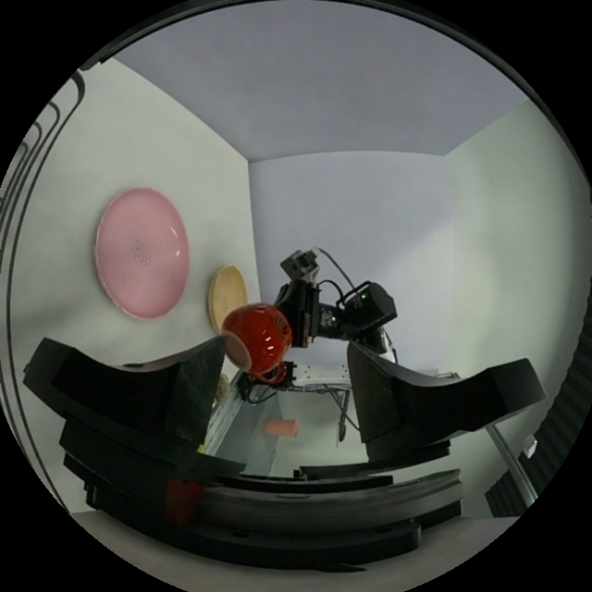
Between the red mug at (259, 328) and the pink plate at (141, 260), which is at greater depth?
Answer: The pink plate
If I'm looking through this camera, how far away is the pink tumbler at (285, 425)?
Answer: 73.9 cm
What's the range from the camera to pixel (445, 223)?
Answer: 72.3 cm
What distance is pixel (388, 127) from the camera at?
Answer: 49.6 cm
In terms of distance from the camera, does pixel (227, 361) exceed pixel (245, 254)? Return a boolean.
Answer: False
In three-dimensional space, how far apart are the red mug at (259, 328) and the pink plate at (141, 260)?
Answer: 22.3 cm
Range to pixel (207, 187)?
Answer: 46.2 cm
